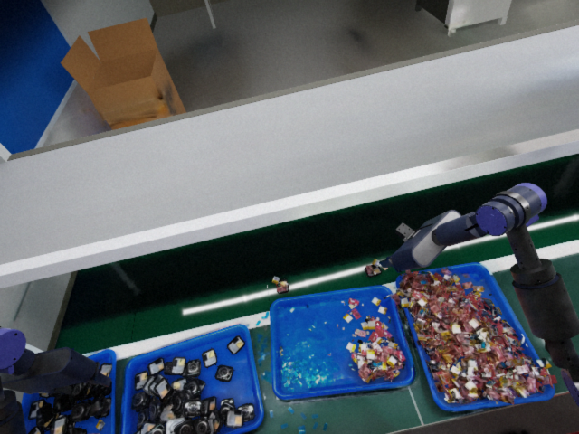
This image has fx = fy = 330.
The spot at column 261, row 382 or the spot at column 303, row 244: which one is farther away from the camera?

the spot at column 303, row 244

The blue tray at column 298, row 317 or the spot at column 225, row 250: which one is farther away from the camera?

the spot at column 225, row 250

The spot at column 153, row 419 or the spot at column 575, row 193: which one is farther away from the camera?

the spot at column 575, row 193

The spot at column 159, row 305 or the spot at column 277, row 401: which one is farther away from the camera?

the spot at column 159, row 305

